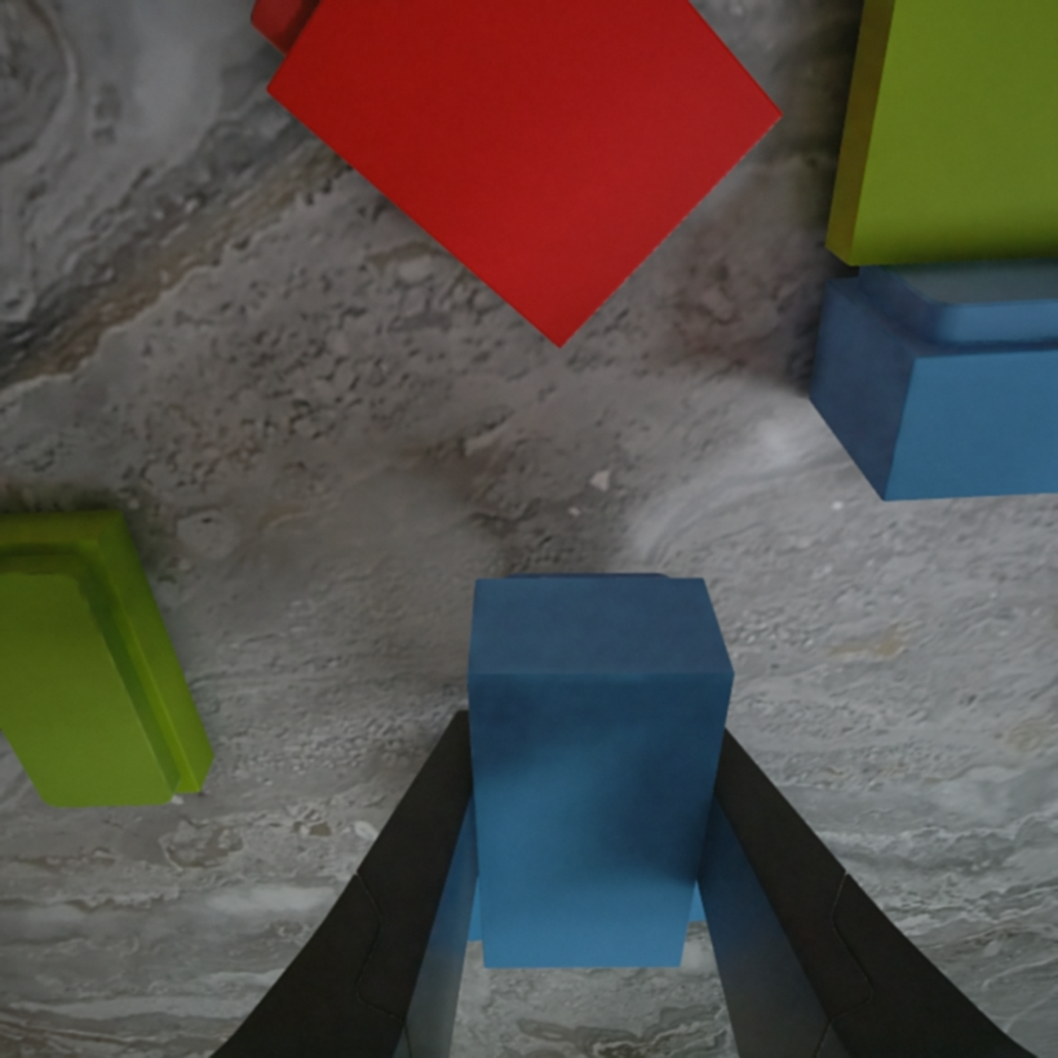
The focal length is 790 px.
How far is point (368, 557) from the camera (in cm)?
14.3
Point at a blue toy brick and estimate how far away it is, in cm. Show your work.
Location: (619, 660)
Opposite edges: (472, 770), (716, 770)
Apparent size = 716 − 472 = 244 px
Real size ≈ 3.1 cm
Depth = focal length × real size ÷ apparent size = 790 × 3.1 ÷ 244 = 10.0 cm
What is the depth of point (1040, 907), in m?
0.205
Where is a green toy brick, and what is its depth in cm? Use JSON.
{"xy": [132, 699], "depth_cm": 14.4}
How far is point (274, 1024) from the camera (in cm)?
7.5
